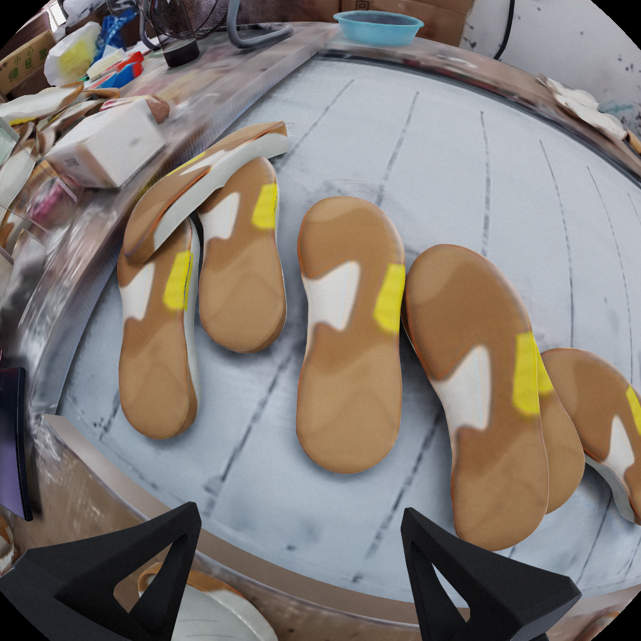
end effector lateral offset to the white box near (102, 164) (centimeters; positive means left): 24
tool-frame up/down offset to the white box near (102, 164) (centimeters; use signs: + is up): 24
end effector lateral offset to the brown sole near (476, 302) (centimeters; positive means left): -13
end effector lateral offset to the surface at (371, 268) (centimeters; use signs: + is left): -5
